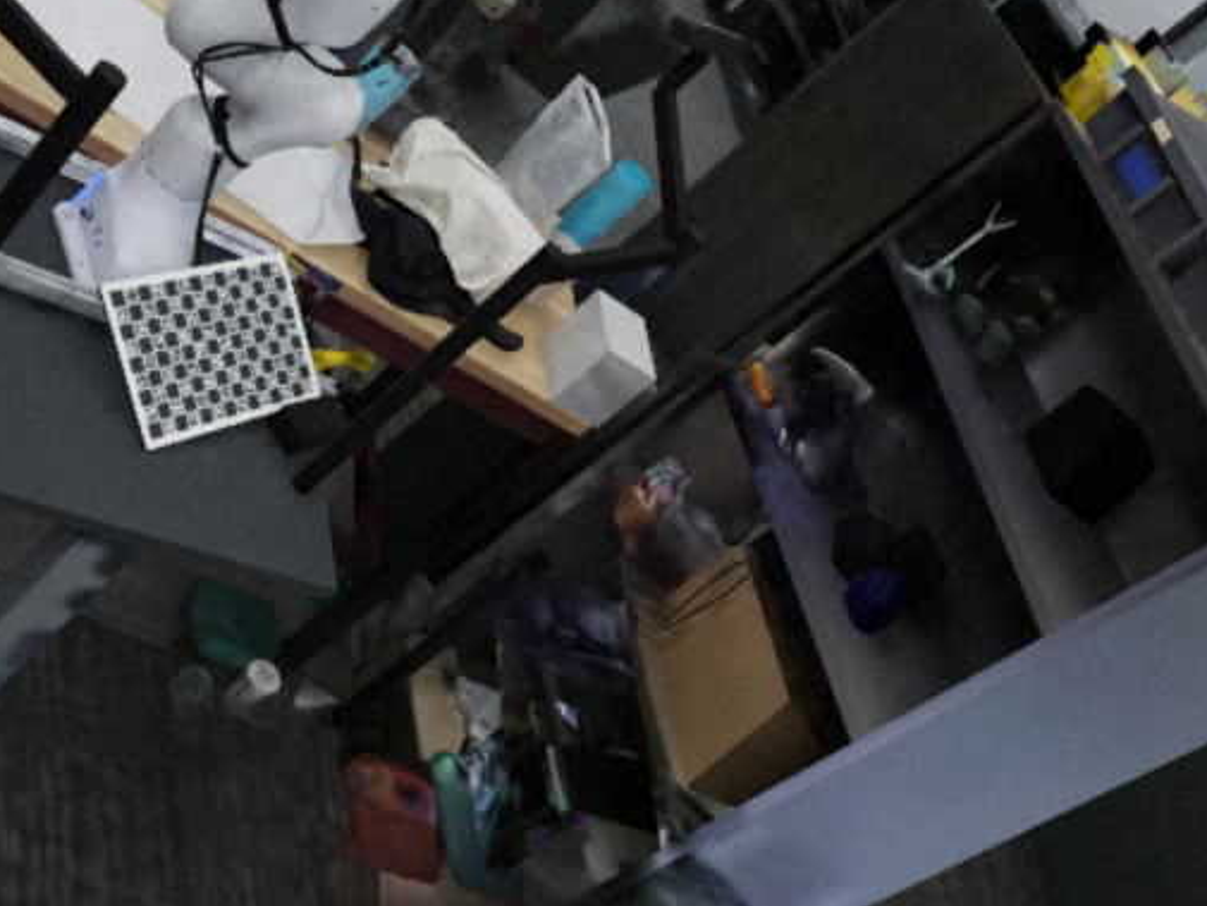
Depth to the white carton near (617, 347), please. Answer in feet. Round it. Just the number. 8
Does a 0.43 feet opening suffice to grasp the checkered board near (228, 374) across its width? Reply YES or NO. NO.
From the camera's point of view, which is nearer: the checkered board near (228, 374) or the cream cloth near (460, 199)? checkered board
